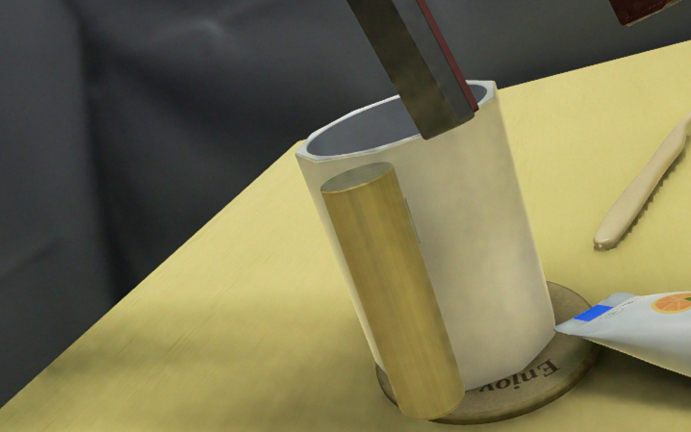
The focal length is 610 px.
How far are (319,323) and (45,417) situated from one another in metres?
0.168

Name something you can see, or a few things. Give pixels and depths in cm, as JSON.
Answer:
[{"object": "white mug", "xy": [470, 309], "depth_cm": 22.8}, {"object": "white toothpaste tube", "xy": [627, 321], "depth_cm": 20.9}, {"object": "wooden toothbrush", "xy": [644, 183], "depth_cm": 33.6}]

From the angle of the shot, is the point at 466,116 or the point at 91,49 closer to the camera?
the point at 466,116

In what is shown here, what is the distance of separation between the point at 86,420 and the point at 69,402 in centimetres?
3.2

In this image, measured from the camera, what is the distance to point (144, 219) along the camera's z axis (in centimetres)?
101.4

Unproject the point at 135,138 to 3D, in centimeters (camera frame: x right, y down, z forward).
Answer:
(-35.6, -13.2, 102.3)

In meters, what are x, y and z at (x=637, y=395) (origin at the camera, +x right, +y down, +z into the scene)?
(0.104, 0.064, 0.216)

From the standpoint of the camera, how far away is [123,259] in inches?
39.68

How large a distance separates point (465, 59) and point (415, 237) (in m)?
0.588

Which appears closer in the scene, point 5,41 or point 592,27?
point 592,27

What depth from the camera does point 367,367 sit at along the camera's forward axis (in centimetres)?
28.7

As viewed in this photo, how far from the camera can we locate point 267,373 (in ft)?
1.020

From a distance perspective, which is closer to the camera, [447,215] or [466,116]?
[466,116]

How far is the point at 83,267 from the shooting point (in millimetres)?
943

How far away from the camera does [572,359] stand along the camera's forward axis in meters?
0.237

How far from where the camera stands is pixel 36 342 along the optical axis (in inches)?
32.71

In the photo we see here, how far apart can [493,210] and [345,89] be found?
596mm

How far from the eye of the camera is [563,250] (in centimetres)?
32.2
